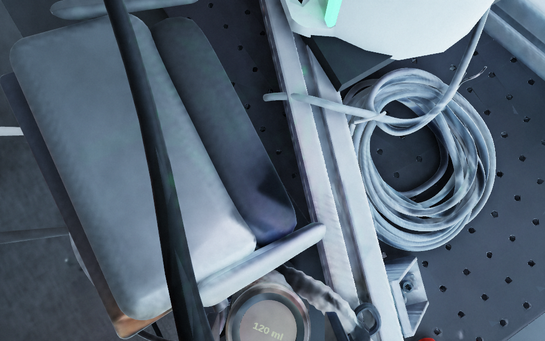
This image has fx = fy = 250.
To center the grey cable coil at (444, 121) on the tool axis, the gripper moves 14.0 cm right and 13.8 cm up.
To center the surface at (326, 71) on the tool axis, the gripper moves 4.1 cm right and 17.2 cm up.
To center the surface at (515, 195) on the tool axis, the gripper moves 21.9 cm right and 7.5 cm up.
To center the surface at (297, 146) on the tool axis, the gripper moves 2.0 cm right and 11.6 cm up.
